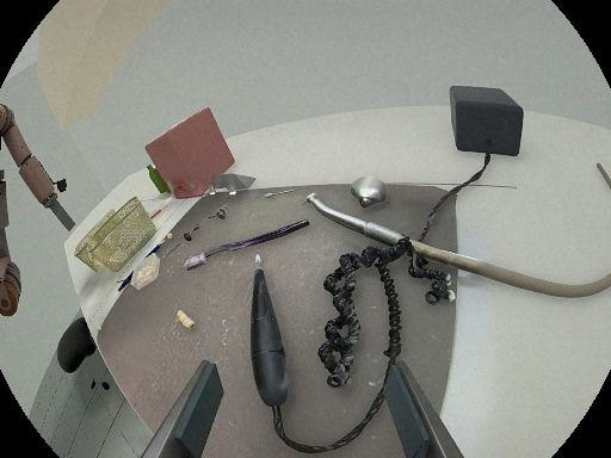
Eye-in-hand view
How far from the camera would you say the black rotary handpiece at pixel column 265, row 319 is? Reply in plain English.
Roughly 18.7 cm.
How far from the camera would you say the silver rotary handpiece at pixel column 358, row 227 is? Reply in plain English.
Roughly 25.0 cm.
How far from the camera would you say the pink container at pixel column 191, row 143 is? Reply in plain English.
Roughly 45.1 cm.
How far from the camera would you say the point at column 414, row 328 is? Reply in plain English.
Roughly 16.2 cm.
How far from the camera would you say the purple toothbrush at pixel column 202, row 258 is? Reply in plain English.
Roughly 30.3 cm.
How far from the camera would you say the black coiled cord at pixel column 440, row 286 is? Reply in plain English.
Roughly 16.6 cm.
